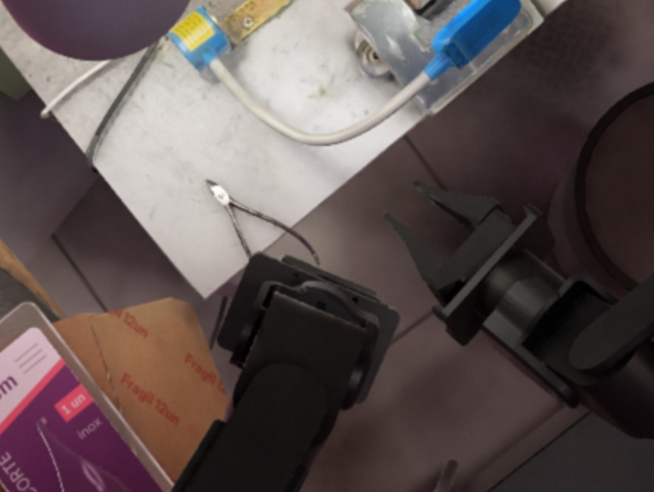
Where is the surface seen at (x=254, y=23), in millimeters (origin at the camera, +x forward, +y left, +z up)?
(1130, 56, 172)

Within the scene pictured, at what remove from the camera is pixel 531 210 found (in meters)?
1.006

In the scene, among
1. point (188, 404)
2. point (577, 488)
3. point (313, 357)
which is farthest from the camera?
point (577, 488)

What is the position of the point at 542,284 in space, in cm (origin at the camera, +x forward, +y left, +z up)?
(98.4, -14.6, -2.6)

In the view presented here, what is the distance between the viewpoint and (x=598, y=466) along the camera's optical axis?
177.4 cm

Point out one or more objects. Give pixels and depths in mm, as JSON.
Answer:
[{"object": "purple nipper package", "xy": [58, 477], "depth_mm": 1006}, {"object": "blue gooseneck lamp", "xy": [187, 35], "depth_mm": 1075}]

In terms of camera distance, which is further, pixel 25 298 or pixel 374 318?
pixel 25 298

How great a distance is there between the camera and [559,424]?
1.866 m

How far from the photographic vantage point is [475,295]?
101.0 cm

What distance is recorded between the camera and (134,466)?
3.290ft

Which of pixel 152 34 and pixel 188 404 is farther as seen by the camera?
pixel 188 404

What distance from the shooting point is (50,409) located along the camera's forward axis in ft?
3.309

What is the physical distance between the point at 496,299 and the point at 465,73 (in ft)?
0.620

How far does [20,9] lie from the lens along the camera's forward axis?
72.2cm

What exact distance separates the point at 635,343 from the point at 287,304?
230 millimetres

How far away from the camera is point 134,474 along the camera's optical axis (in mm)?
1002

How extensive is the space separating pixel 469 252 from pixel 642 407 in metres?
0.167

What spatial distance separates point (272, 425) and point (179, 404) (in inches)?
12.14
